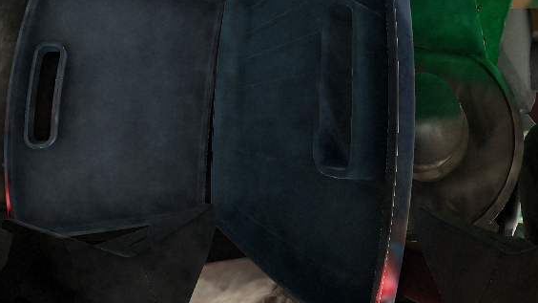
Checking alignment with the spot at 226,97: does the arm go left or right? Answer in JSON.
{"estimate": "left"}
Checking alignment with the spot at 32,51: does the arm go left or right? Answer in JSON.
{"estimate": "left"}
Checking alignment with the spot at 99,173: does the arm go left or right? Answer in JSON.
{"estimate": "left"}
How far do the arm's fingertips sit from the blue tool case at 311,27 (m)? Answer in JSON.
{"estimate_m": 0.170}
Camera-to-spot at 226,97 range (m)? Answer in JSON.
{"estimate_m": 0.317}
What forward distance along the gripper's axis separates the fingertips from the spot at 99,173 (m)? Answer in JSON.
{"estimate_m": 0.141}
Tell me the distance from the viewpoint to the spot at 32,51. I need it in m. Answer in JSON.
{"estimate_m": 0.176}
